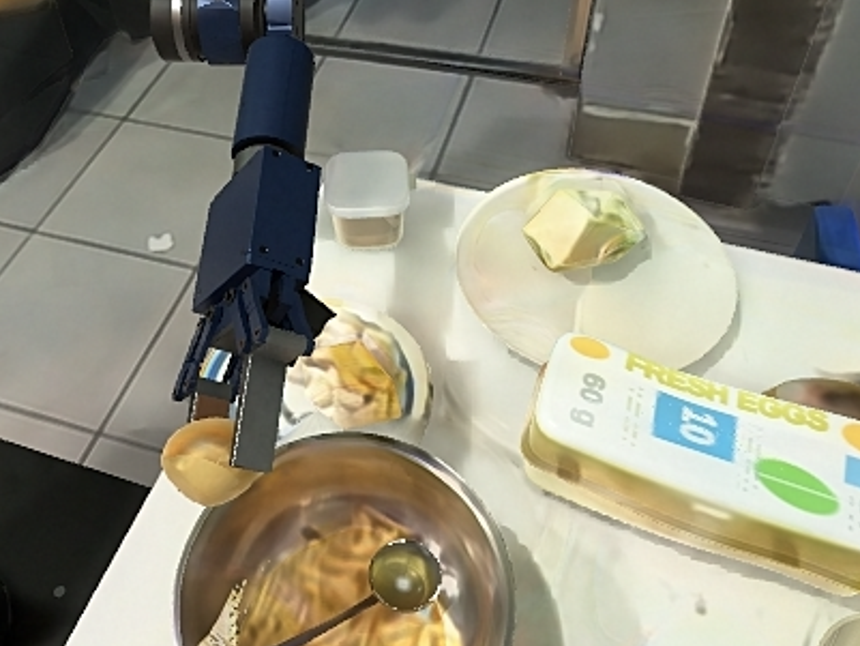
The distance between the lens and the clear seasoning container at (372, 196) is 80.9 cm.
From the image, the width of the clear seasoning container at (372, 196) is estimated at 8.1 cm.
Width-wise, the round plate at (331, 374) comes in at 7.6 cm.
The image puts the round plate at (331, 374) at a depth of 73.4 cm.
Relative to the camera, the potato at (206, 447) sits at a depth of 42.8 cm.
